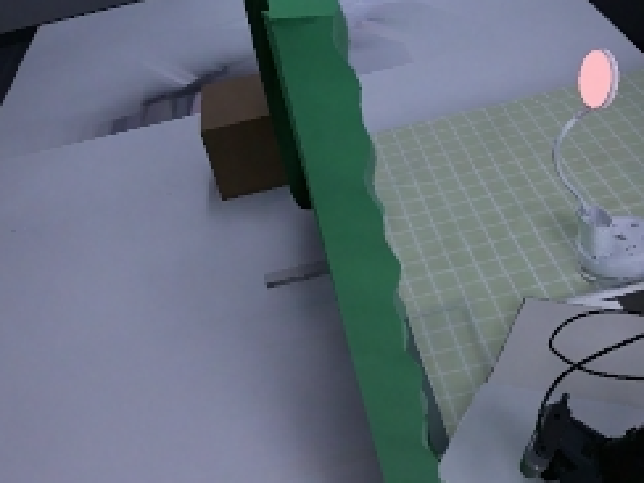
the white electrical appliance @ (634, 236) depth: 1.42 m
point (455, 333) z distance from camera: 1.37 m
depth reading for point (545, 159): 1.72 m
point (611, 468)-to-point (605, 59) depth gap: 0.36 m
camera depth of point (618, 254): 1.39 m
